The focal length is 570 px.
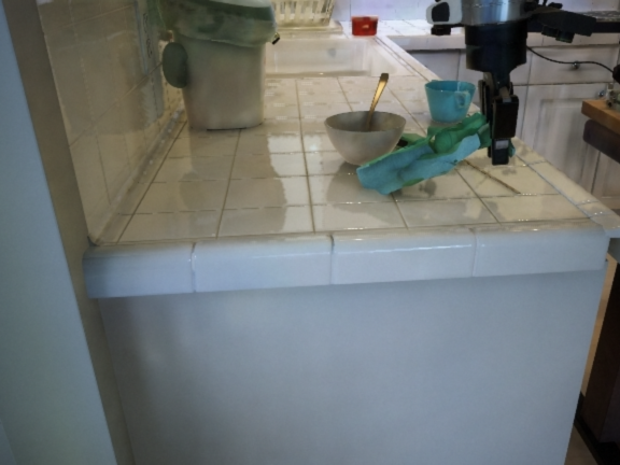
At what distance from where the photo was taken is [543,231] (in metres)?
0.647

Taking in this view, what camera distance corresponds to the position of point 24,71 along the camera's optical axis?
1.699ft

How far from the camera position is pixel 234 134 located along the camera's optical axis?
1.050m

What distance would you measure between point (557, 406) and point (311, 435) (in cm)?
34.3

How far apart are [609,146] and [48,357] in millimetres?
1176

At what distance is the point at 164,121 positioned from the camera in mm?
1069

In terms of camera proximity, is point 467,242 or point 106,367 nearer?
point 467,242

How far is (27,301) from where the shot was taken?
609 millimetres

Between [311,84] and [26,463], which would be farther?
[311,84]

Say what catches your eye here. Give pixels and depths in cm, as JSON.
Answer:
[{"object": "towel", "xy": [436, 153], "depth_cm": 78.6}, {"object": "blue cup", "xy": [458, 95], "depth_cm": 103.2}, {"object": "bin", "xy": [229, 79], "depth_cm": 102.8}]

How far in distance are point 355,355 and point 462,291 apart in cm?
15.7

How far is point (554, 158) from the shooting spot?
8.183ft

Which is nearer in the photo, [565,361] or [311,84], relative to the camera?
[565,361]

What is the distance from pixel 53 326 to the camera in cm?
62.3

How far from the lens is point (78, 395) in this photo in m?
0.665

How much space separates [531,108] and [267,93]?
148.0 centimetres

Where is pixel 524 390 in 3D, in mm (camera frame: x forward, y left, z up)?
(763, -292, -214)

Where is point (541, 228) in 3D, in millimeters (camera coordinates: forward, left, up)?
(652, -270, 4)
